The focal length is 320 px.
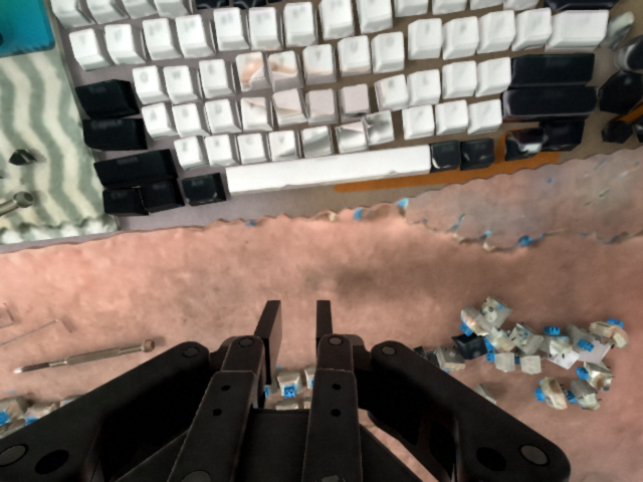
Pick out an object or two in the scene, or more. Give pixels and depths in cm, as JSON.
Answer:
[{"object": "switch", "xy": [586, 398], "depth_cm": 21.0}]

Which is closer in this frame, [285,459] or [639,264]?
[285,459]

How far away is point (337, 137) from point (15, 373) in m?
0.252

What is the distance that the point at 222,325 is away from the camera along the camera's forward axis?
0.206m

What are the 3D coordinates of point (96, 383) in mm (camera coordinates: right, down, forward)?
(-150, 95, 216)

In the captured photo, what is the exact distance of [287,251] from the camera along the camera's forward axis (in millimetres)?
194

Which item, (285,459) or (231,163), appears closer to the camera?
(285,459)

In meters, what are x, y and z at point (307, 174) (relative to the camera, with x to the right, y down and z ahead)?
(-0.007, -0.036, 0.176)

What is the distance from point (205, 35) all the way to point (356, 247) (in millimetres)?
135

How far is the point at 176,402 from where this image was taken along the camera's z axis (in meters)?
0.116

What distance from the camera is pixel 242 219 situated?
0.191m

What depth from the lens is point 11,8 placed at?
0.508 feet

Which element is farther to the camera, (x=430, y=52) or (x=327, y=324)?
(x=430, y=52)

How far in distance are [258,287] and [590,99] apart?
0.209 m

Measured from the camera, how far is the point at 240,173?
0.577 feet

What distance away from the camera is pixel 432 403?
3.61 inches

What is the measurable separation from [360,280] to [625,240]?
16.3cm

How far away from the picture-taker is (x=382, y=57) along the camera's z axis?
161 mm
